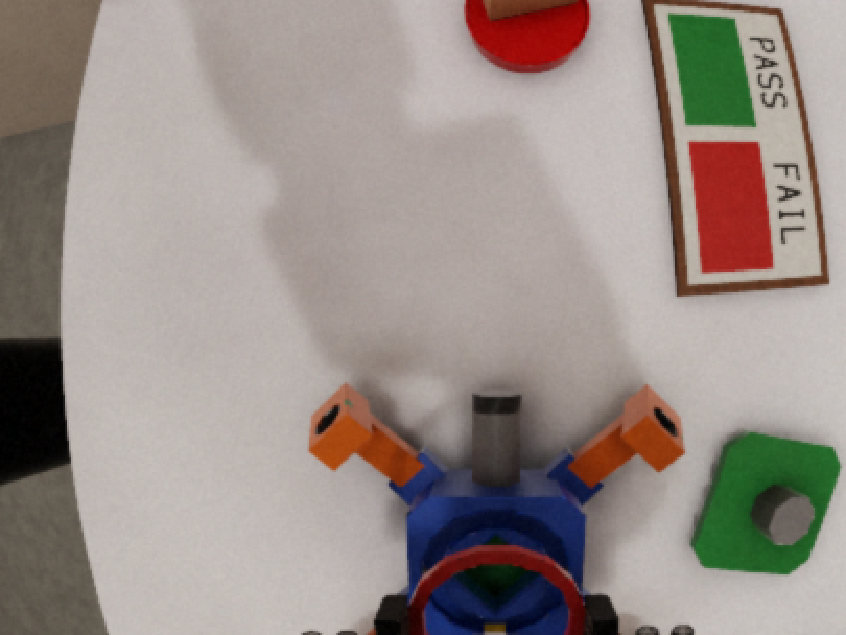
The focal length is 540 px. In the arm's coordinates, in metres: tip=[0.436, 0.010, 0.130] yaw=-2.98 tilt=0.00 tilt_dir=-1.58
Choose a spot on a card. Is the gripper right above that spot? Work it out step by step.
Card: pixel (723, 95)
Spot straight below the gripper: (495, 551)
Error right in the image ~ 0.118 m
Error up in the image ~ 0.209 m
Image right, in the arm's axes = (cos(yaw), sin(yaw)) = (cos(-2.98), sin(-2.98)) = (-0.987, -0.161)
Image up, in the arm's axes = (-sin(yaw), cos(yaw)) = (0.161, -0.987)
Move = error right * image right + error up * image up = 0.118 * (-0.987, -0.161) + 0.209 * (0.161, -0.987) = (-0.083, -0.225) m
Target = tip + move = (0.436, 0.010) + (-0.083, -0.225) = (0.353, -0.215) m
Length of the move = sqrt((-0.083)**2 + (-0.225)**2) = 0.240 m
Lined up (within 0.02 m)? 0.240 >= 0.02, so no
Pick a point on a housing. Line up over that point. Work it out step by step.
Housing: pixel (456, 494)
Spot straight below the gripper: (495, 551)
Error right in the image ~ -0.015 m
Error up in the image ~ 0.031 m
Image right, in the arm's axes = (cos(yaw), sin(yaw)) = (cos(-2.98), sin(-2.98)) = (-0.987, -0.161)
Image up, in the arm's axes = (-sin(yaw), cos(yaw)) = (0.161, -0.987)
Move = error right * image right + error up * image up = -0.015 * (-0.987, -0.161) + 0.031 * (0.161, -0.987) = (0.020, -0.028) m
Target = tip + move = (0.436, 0.010) + (0.020, -0.028) = (0.456, -0.018) m
Length of the move = sqrt(0.020**2 + (-0.028)**2) = 0.034 m
Already lined up (within 0.02 m)? 0.034 >= 0.02, so no
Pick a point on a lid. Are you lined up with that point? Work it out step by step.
Lid: pixel (769, 514)
Spot straight below the gripper: (495, 551)
Error right in the image ~ 0.123 m
Error up in the image ~ 0.007 m
Image right, in the arm's axes = (cos(yaw), sin(yaw)) = (cos(-2.98), sin(-2.98)) = (-0.987, -0.161)
Image up, in the arm's axes = (-sin(yaw), cos(yaw)) = (0.161, -0.987)
Move = error right * image right + error up * image up = 0.123 * (-0.987, -0.161) + 0.007 * (0.161, -0.987) = (-0.120, -0.027) m
Target = tip + move = (0.436, 0.010) + (-0.120, -0.027) = (0.316, -0.017) m
Length of the move = sqrt((-0.120)**2 + (-0.027)**2) = 0.123 m
Lined up (within 0.02 m)? 0.123 >= 0.02, so no
